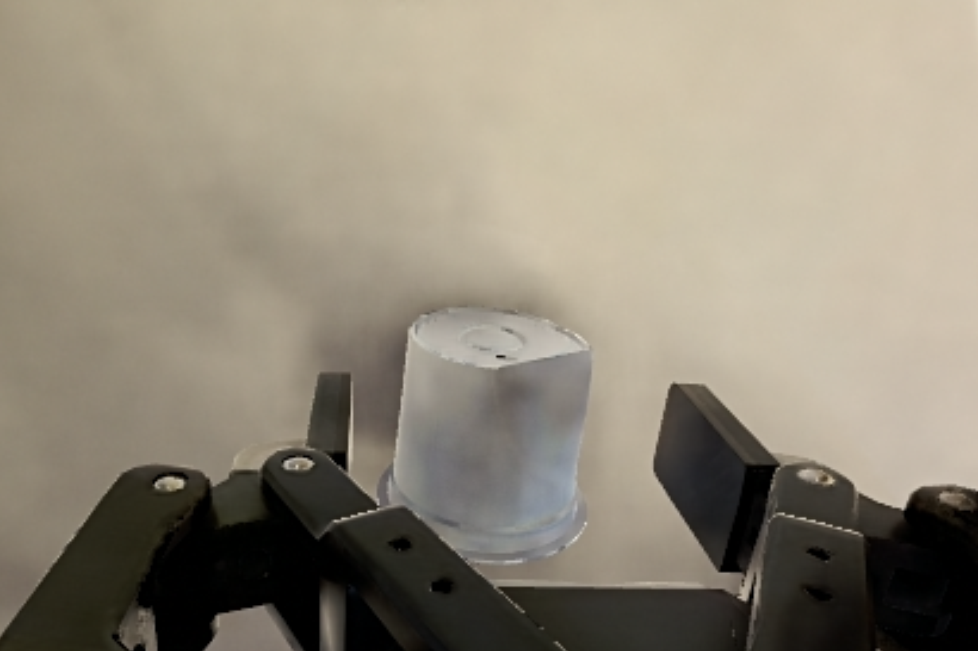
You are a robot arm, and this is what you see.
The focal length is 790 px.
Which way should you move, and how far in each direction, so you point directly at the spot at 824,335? right by 8.5 cm, up by 0.6 cm
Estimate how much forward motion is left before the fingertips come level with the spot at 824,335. 2.8 cm
